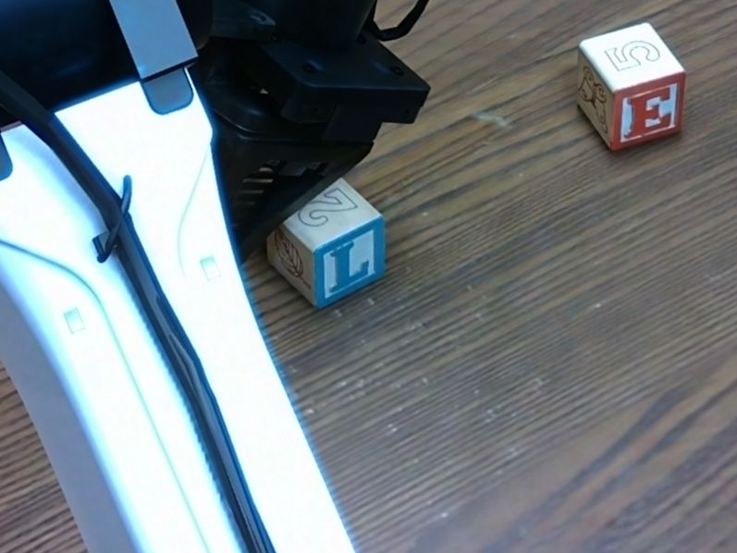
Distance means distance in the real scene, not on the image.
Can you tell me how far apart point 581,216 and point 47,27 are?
0.442m

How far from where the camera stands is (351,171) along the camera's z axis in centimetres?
108.8

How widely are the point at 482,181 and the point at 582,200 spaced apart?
3.8 cm

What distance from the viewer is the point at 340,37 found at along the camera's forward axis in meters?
0.969

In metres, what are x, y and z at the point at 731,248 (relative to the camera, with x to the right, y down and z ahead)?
(0.130, -0.010, 1.057)

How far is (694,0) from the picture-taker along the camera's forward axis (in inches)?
45.53

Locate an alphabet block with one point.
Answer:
(631, 90)

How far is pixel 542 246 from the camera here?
1.059 metres

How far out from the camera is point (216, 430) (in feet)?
2.122

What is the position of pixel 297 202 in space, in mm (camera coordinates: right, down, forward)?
(-24, -25, 1005)

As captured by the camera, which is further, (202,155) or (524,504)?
(524,504)

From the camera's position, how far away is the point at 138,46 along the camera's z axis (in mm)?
657

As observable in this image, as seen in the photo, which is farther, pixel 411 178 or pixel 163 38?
pixel 411 178

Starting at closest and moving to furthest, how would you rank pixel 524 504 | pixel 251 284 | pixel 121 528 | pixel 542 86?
1. pixel 121 528
2. pixel 524 504
3. pixel 251 284
4. pixel 542 86

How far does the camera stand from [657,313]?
1.034 metres

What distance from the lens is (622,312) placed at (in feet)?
3.395

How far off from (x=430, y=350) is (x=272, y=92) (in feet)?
0.402

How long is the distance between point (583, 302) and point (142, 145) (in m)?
0.404
